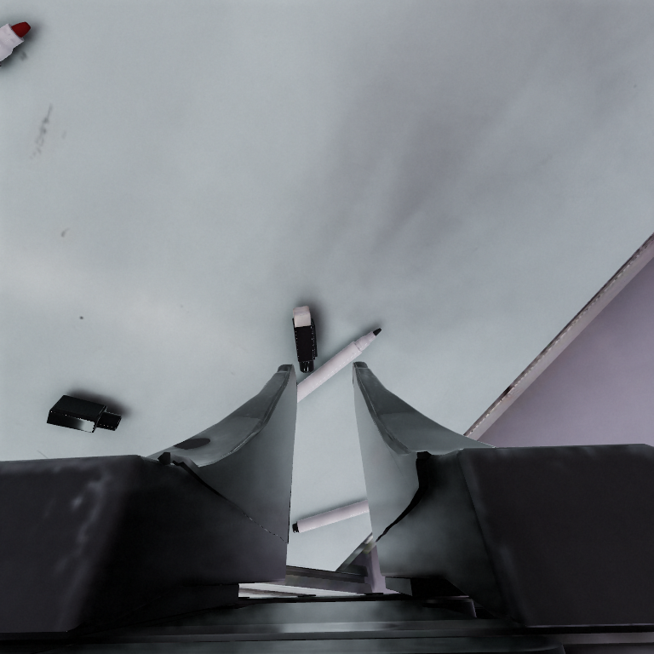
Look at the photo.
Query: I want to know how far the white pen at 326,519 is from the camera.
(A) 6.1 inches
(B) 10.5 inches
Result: (B) 10.5 inches
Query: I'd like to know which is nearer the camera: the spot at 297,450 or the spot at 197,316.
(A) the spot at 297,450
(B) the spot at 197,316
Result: (B) the spot at 197,316
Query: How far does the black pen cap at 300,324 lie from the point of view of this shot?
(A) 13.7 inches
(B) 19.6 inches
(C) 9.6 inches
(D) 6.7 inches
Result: (D) 6.7 inches
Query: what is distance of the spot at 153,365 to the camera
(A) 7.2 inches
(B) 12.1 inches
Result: (A) 7.2 inches
